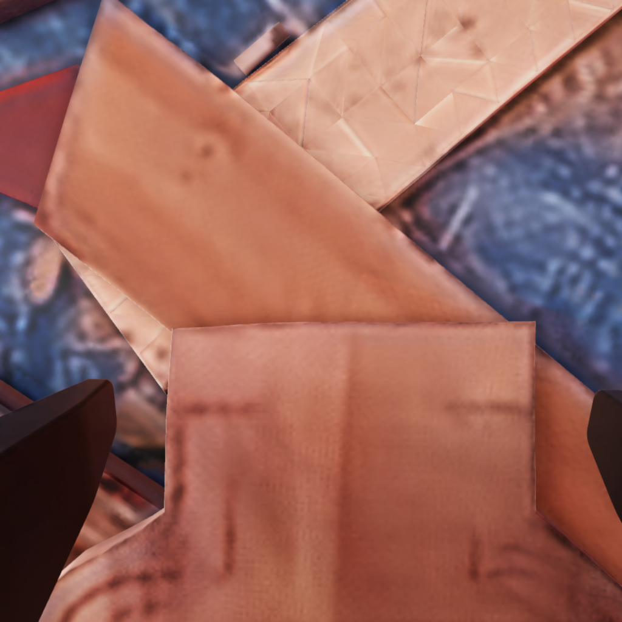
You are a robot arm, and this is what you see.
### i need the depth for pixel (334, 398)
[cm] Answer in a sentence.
The depth is 12.9 cm.

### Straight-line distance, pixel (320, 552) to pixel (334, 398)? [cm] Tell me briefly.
Somewhere around 3.2 cm.

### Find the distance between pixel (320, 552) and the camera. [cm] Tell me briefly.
Roughly 12.9 cm from the viewpoint.

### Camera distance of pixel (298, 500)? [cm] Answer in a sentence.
It's 12.9 cm away.

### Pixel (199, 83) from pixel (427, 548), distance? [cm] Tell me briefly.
Close to 11.2 cm.

